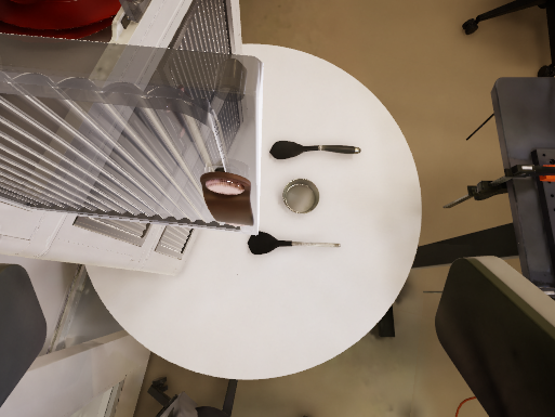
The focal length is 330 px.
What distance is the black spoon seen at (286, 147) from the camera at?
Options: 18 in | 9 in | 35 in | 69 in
35 in

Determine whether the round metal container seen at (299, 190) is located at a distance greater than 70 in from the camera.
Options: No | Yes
No

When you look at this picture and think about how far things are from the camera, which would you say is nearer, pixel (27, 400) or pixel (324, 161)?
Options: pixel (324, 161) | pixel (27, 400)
pixel (27, 400)

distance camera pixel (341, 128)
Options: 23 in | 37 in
37 in

